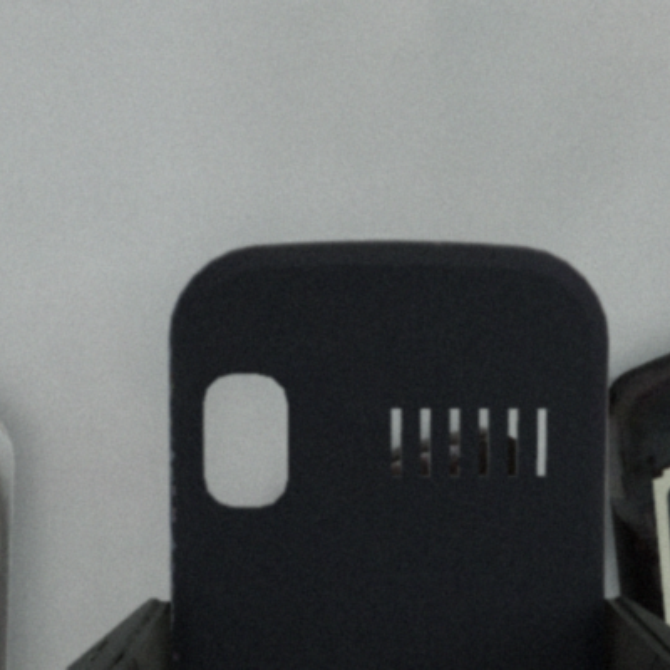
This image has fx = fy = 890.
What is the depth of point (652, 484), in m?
0.213
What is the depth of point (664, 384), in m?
0.210
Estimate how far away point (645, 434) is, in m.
0.210
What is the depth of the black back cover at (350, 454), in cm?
10.4
